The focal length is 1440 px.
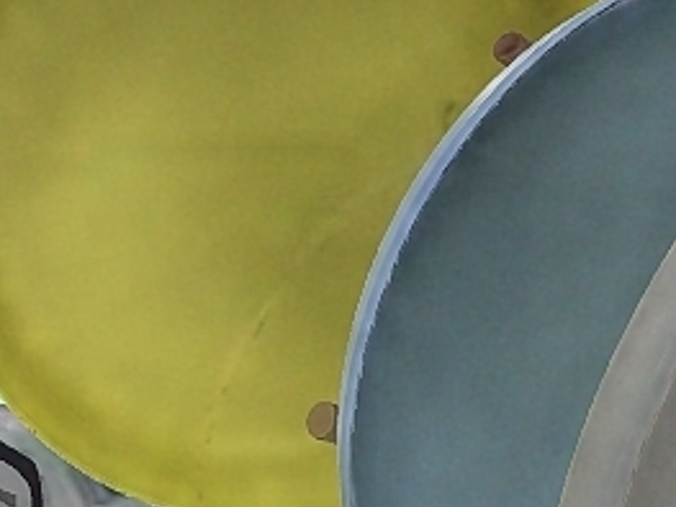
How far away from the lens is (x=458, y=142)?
258mm

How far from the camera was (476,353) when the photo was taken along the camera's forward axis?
29.0cm

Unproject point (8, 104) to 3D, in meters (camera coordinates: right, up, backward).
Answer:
(-0.073, 0.033, -0.340)

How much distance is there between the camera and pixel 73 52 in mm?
343

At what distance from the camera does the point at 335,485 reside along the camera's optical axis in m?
0.39

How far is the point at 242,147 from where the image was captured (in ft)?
1.20

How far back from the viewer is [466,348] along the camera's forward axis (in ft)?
0.95

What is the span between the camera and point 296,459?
39.0 centimetres

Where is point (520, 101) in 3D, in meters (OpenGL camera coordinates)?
(0.036, 0.030, -0.280)

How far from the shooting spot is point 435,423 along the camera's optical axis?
29.0 cm

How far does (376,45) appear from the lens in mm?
374

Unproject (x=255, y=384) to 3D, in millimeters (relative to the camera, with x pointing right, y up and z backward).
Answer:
(-21, -34, -382)
